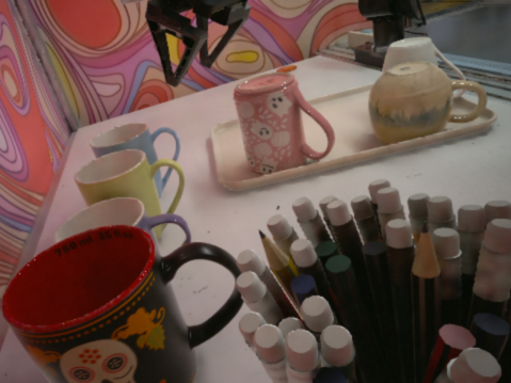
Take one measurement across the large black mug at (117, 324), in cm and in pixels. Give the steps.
True span ~ 13.5 cm
Edge pixels: (45, 378), (221, 248)
Span in pixels = sqrt((221 - 45)**2 + (378 - 248)**2) = 219 px
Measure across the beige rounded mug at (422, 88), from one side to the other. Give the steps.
True span ~ 9.8 cm
Edge pixels: (416, 61), (434, 133)
Span in pixels = sqrt((434 - 416)**2 + (133 - 61)**2) = 74 px
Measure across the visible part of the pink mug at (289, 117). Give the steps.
True span ~ 10.5 cm
Edge pixels: (240, 130), (317, 111)
Span in pixels = sqrt((317 - 240)**2 + (130 - 111)**2) = 79 px
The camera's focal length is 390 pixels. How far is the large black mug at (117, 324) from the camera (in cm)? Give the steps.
Distance from the camera = focal length * true span / span in pixels = 390 * 13.5 / 219 = 24.0 cm
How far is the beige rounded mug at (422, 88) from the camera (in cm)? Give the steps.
Distance from the camera = focal length * true span / span in pixels = 390 * 9.8 / 74 = 51.6 cm
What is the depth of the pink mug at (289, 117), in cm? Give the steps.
Distance from the camera = focal length * true span / span in pixels = 390 * 10.5 / 79 = 51.8 cm
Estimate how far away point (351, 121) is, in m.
0.642
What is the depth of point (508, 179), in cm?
41.6
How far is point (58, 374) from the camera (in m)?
0.238
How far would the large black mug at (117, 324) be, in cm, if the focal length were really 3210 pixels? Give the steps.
Distance from the camera = focal length * true span / span in pixels = 3210 * 13.5 / 219 = 197.9 cm
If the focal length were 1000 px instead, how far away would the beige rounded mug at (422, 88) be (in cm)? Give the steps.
Distance from the camera = focal length * true span / span in pixels = 1000 * 9.8 / 74 = 132.4 cm
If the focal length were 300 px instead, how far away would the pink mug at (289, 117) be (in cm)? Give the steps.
Distance from the camera = focal length * true span / span in pixels = 300 * 10.5 / 79 = 39.9 cm
